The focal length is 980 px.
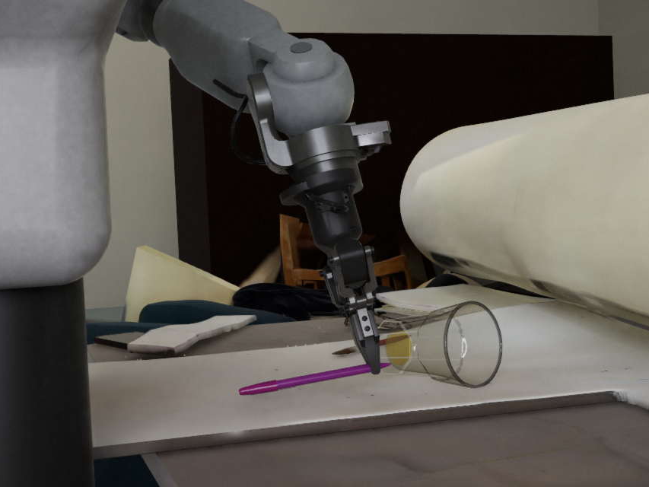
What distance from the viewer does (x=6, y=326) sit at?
63.6 centimetres

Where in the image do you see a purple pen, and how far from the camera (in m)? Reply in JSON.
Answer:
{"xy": [310, 379], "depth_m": 0.926}

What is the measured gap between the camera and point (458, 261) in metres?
1.768

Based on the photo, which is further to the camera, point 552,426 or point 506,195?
point 506,195

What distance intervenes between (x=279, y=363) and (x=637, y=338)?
17.33 inches

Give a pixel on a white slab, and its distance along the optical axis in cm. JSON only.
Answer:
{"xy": [179, 338], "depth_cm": 138.2}

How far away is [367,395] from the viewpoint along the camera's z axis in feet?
3.187

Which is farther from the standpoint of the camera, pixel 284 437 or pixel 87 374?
pixel 284 437

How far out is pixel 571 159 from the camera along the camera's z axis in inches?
49.87

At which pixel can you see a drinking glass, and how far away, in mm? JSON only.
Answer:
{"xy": [427, 342], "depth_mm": 984}

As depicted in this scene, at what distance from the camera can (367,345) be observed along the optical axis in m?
0.933

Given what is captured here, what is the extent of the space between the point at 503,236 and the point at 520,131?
0.588 ft

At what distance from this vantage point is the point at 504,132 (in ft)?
5.206

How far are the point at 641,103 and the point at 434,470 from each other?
675 mm

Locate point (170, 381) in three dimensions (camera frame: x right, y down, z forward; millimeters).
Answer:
(-173, 155, 1095)

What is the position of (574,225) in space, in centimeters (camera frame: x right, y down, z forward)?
(31.3, -2.2, 122.8)

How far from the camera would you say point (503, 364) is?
1.109m

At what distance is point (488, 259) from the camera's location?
1.561 meters

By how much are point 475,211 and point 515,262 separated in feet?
0.429

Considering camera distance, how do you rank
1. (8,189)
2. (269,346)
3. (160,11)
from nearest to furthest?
(8,189) < (160,11) < (269,346)
